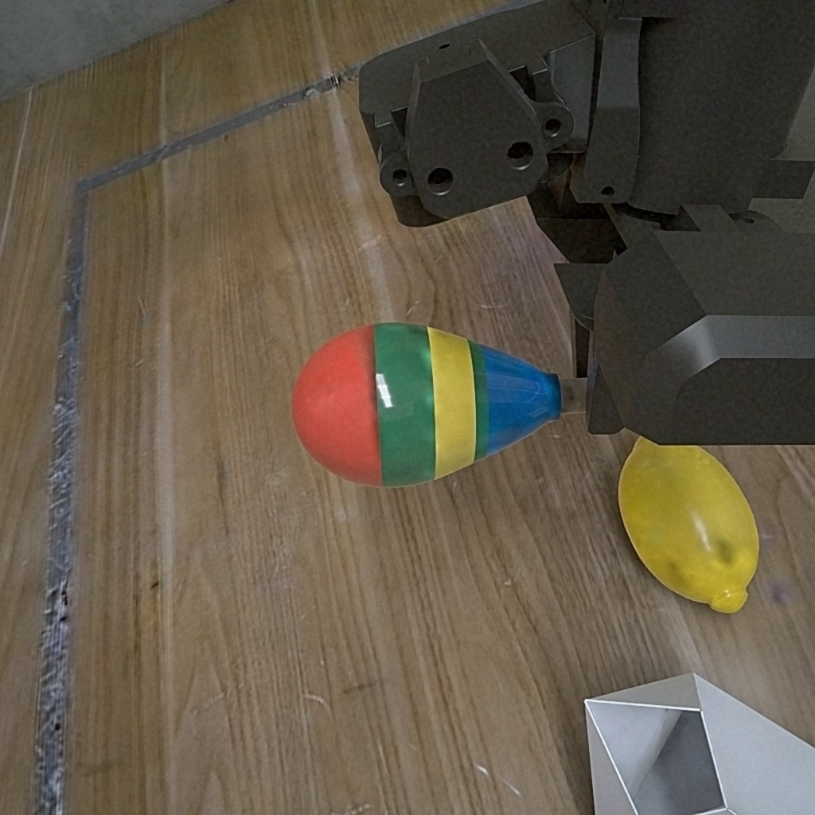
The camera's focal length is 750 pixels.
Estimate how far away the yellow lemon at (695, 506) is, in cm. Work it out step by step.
Actual size: about 6.5 cm
Edge pixels: (663, 583), (716, 459)
Size in the image = sqrt((716 - 663)^2 + (583 - 459)^2) = 135 px
Distance from the camera = focal length * actual size / size in the image = 750 * 6.5 / 135 = 36.1 cm
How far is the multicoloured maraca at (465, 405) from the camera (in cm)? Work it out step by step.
Actual size: about 10.0 cm
Edge pixels: (291, 405), (585, 405)
Size in the image = 585 - 291 = 294 px
Distance from the camera = focal length * actual size / size in the image = 750 * 10.0 / 294 = 25.5 cm
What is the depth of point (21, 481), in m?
0.558
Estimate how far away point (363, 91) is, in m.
0.191
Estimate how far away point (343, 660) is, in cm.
41.7
